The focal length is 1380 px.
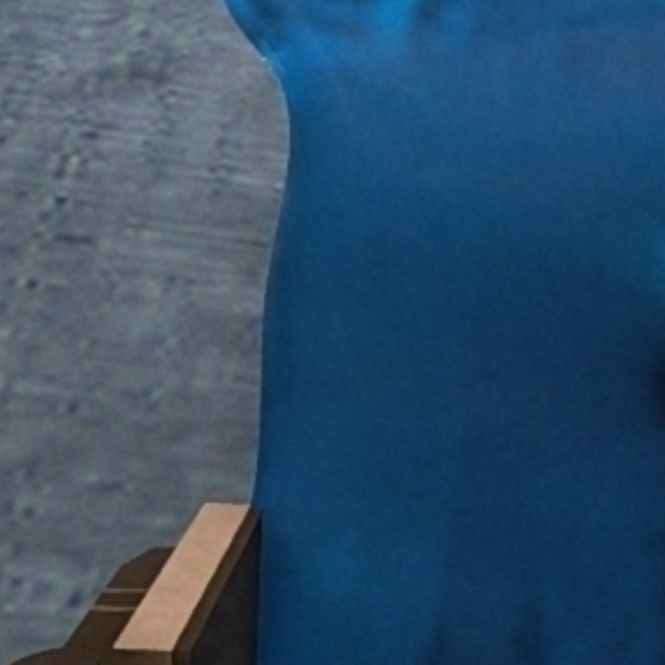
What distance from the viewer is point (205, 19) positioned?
0.342m

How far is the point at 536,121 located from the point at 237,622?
0.062 metres

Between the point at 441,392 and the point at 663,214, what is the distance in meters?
0.031

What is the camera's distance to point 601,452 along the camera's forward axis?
0.143 m

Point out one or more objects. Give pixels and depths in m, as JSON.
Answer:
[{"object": "blue wrapped snack packet", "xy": [439, 47], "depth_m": 0.160}]

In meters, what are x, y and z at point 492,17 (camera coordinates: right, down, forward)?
(0.019, -0.038, 0.162)

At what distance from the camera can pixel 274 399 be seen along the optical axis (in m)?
0.151

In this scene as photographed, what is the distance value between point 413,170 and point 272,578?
46mm

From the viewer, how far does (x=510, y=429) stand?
144 millimetres

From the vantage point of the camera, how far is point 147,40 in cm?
34.1

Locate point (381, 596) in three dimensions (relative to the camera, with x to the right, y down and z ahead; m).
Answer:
(0.005, 0.027, 0.148)

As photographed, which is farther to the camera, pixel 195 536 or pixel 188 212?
pixel 188 212

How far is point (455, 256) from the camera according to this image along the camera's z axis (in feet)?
0.484

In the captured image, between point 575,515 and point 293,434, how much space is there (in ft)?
0.101

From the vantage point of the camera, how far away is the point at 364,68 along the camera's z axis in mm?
156

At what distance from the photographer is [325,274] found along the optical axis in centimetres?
15.0
